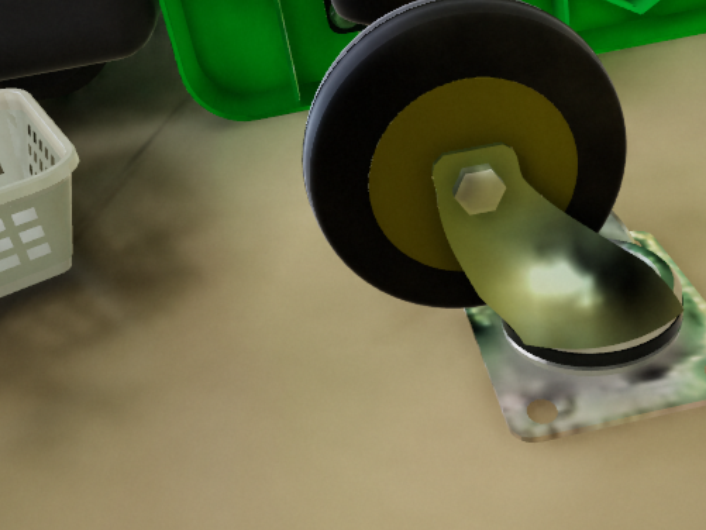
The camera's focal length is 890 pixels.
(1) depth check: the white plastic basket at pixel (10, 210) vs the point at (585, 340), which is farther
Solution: white plastic basket at pixel (10, 210)
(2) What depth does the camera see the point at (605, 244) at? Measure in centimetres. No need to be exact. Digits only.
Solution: 25
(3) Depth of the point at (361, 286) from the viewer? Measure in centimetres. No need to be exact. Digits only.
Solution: 34
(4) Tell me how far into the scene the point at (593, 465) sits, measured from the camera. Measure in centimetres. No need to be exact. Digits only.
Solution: 24
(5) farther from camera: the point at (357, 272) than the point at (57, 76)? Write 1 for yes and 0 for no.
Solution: 0
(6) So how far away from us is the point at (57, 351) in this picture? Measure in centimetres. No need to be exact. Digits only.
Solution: 34
